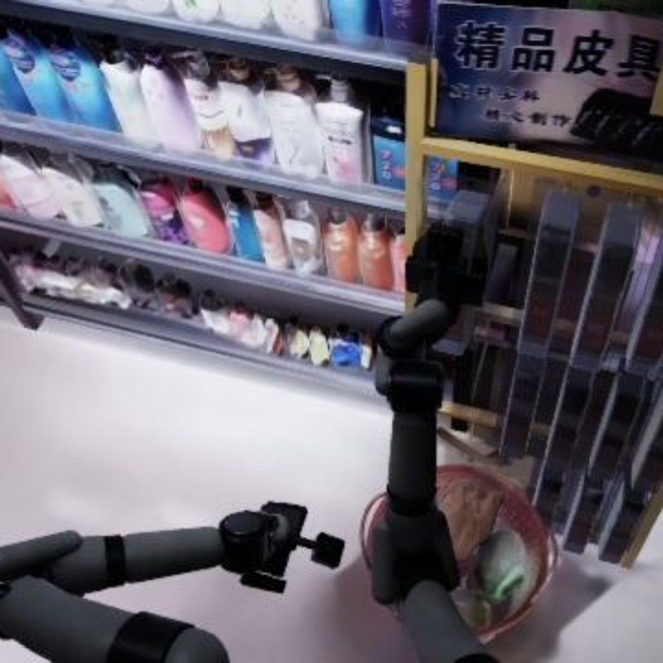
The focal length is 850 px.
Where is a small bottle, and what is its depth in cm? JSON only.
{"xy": [214, 314], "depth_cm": 202.8}
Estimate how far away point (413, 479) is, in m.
1.028
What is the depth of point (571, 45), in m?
1.016
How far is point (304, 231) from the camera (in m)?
1.614
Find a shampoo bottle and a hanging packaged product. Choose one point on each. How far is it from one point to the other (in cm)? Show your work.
Shampoo bottle: at (380, 267), depth ~ 163.7 cm
Hanging packaged product: at (606, 251), depth ~ 109.2 cm
Gap across the image ~ 31.0 cm
Depth gap = 163.7 - 109.2 = 54.5 cm
Straight-line distance = sqrt(gap across the image**2 + depth gap**2) = sqrt(31.0**2 + 54.5**2) = 62.7 cm
